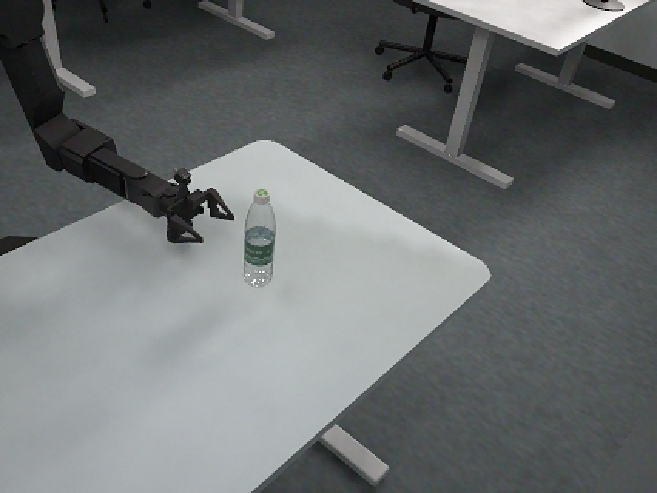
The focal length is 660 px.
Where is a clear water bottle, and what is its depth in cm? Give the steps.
Location: (259, 216)
Edge pixels: (244, 244), (274, 244)
Span in the image = 274 - 244 = 30 px
Real span ~ 6.1 cm
Depth = focal length * real span / span in the image = 660 * 6.1 / 30 = 134.2 cm
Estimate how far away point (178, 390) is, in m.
1.170
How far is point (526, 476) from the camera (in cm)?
193.6
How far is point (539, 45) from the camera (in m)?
2.651
